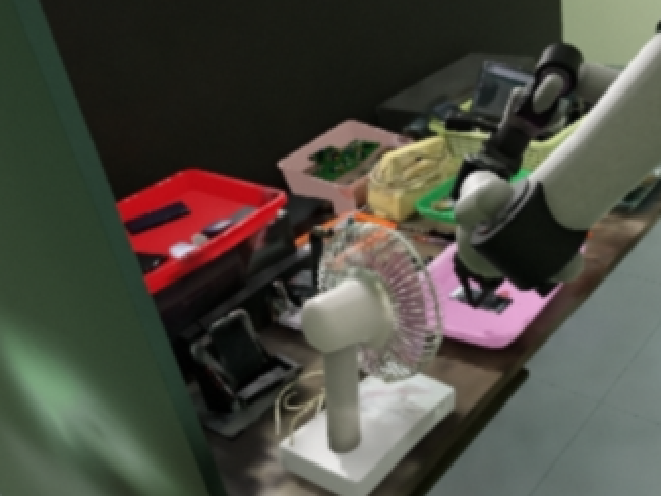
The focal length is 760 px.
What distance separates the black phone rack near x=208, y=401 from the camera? 1.1 m
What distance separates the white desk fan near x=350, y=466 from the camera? 0.9 m
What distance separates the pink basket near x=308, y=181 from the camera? 1.6 m
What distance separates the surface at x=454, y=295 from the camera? 1.1 m
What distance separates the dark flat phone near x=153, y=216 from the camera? 1.3 m
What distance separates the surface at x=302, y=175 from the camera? 1.6 m
